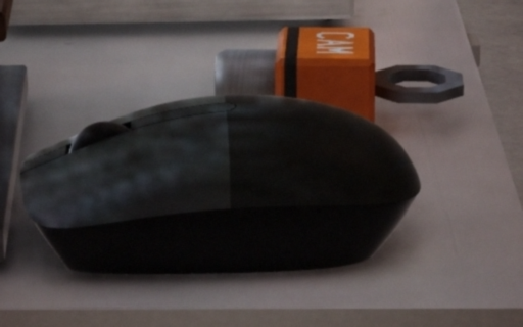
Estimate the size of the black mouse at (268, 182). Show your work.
Physical size ≈ 11.0 cm
Opposite edges: (20, 189), (419, 179)
Size in the image = √((419 - 20)² + (189 - 179)²) = 399 px
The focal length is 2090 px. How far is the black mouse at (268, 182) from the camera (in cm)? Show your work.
Depth = focal length · physical size / size in the image = 2090 · 11.0 / 399 = 57.6 cm
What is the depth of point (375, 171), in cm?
57.0
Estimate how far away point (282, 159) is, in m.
0.56
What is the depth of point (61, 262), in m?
0.58
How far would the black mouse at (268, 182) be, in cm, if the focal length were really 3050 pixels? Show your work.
Depth = focal length · physical size / size in the image = 3050 · 11.0 / 399 = 84.1 cm
